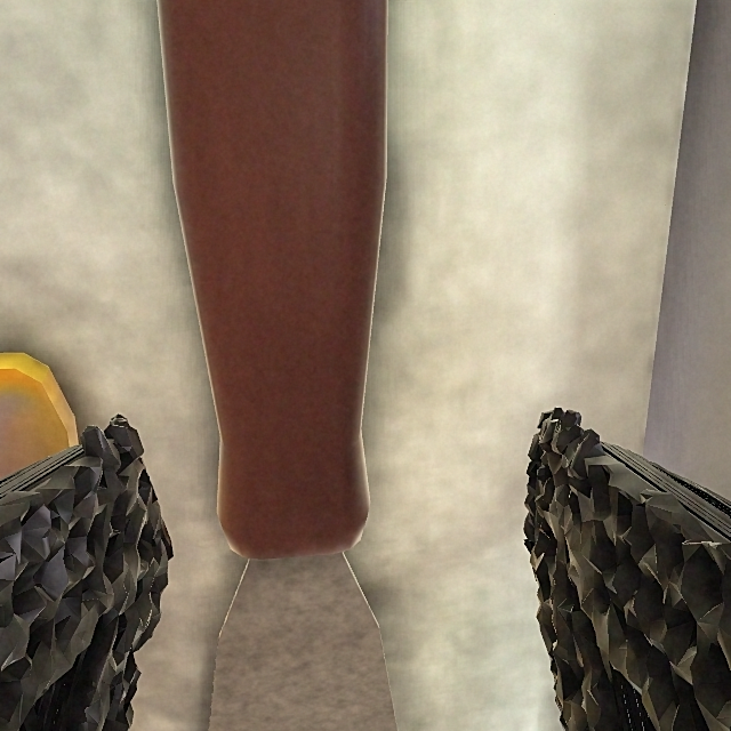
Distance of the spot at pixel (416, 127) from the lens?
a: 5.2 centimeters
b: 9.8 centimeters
b: 9.8 centimeters
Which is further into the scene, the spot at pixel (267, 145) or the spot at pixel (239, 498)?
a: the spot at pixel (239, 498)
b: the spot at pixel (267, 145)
a: the spot at pixel (239, 498)
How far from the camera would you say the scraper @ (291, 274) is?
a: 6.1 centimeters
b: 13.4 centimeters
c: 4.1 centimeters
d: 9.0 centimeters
d: 9.0 centimeters
